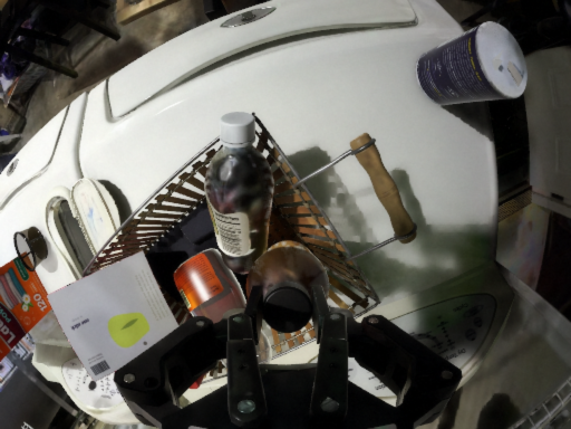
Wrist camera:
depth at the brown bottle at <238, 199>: 20.9 cm
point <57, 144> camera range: 33.2 cm
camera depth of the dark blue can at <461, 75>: 18.9 cm
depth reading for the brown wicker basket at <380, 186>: 19.4 cm
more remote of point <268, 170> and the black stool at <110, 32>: The black stool at <110, 32>
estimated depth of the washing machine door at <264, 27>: 28.8 cm
